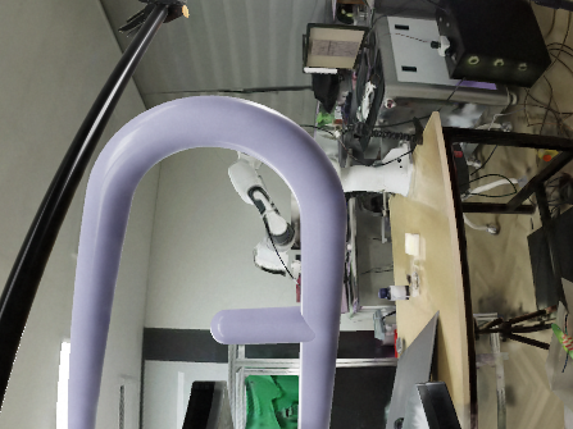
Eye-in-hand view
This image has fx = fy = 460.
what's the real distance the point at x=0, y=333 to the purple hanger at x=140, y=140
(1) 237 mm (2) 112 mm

1

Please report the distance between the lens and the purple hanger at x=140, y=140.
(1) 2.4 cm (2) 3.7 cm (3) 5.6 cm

3

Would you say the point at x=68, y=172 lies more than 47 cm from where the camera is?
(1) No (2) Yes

1

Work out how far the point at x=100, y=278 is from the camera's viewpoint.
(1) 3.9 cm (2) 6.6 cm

2

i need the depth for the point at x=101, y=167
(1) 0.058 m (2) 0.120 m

1

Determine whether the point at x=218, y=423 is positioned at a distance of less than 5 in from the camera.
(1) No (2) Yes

2

